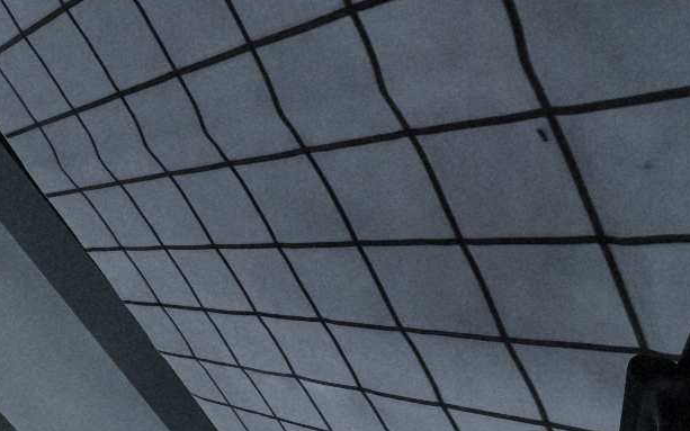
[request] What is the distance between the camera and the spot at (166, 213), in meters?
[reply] Around 0.331 meters.
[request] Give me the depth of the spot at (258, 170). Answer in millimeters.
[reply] Around 262 millimeters.
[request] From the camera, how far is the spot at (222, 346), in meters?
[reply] Around 0.382 meters.
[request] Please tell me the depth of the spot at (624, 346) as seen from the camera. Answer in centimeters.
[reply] Around 19.8 centimeters.
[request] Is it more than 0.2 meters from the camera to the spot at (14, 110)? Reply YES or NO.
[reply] YES.
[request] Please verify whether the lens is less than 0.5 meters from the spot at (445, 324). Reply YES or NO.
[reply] YES.
